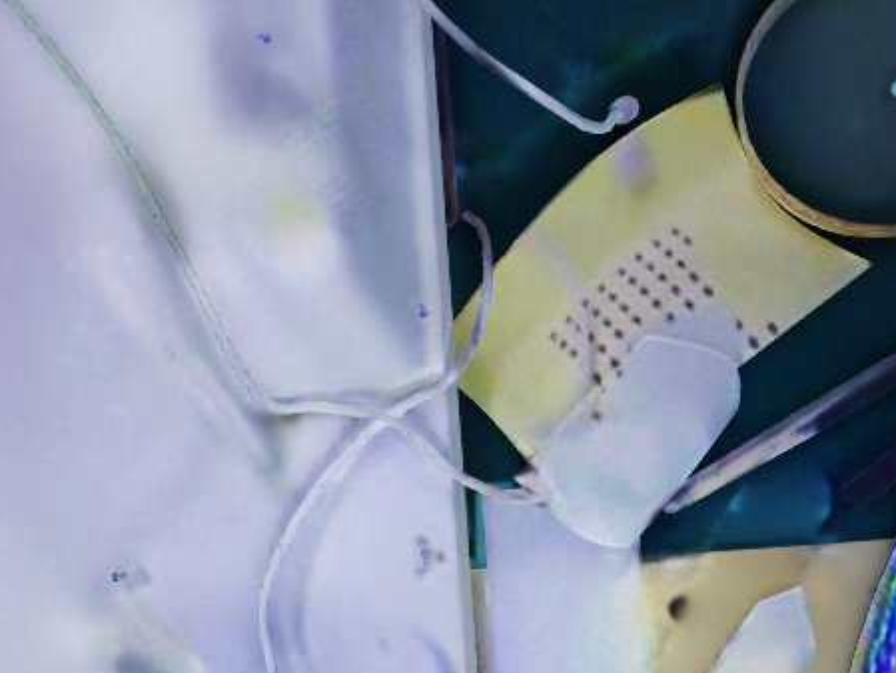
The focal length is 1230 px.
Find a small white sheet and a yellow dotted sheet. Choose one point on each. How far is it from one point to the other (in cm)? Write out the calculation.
Small white sheet: at (653, 436), depth ≈ 38.9 cm
Yellow dotted sheet: at (575, 276), depth ≈ 39.1 cm
Offset in the image plane ≈ 5.6 cm
Depth offset = 39.1 − 38.9 = 0.2 cm
Distance = √(offset in the image plane² + depth offset²) = √(5.6² + 0.2²) = 5.6 cm
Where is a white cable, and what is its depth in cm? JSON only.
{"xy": [230, 350], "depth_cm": 35.1}
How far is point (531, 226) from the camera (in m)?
0.377
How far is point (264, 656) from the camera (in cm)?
34.4
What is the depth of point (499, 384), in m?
0.396
